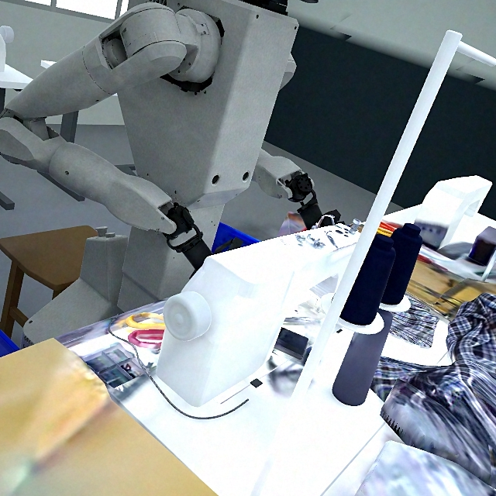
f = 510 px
Question: Would a ruler show the handwheel as wider than 20 cm? Reply YES or NO.
Answer: NO.

Question: Distance from the scissors at (149, 330) to the handwheel at (185, 318) (cm)?
Answer: I get 26.2 cm.

